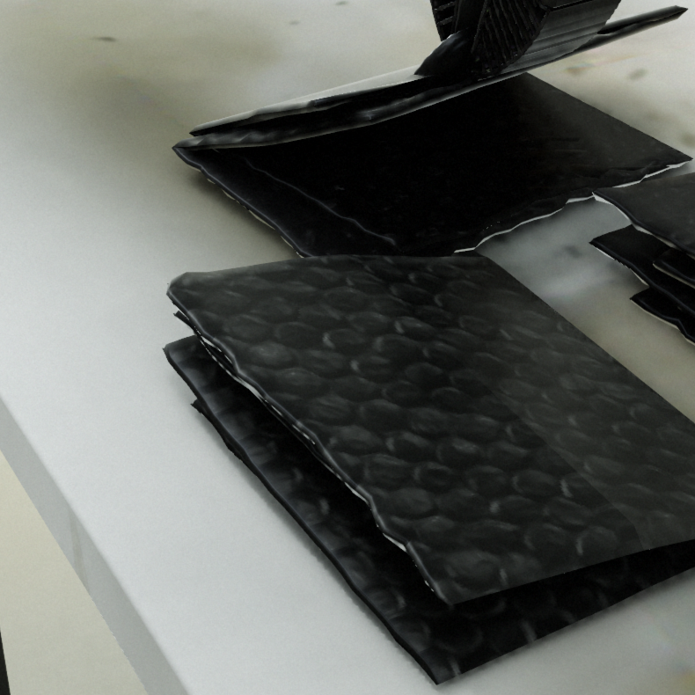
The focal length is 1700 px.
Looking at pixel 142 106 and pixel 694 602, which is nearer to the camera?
pixel 694 602

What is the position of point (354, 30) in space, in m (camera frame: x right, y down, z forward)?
(0.003, -0.122, 0.655)

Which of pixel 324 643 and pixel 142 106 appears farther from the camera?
pixel 142 106

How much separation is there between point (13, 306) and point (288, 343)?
0.112 meters

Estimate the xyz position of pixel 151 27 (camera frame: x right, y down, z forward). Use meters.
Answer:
(-0.077, -0.125, 0.665)

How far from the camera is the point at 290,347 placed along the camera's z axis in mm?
421

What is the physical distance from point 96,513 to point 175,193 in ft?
0.548

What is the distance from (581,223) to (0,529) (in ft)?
3.552

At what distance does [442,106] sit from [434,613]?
0.832 feet

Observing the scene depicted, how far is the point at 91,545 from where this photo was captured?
41.0 cm

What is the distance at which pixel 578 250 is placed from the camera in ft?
1.699

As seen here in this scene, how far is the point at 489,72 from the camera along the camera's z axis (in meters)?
0.486

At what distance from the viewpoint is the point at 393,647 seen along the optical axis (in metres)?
0.375

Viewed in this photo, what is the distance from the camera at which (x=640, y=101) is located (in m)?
0.597

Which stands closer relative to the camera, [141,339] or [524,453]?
[524,453]

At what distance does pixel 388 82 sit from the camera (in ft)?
1.712

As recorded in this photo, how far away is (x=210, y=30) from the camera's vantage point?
0.665 meters
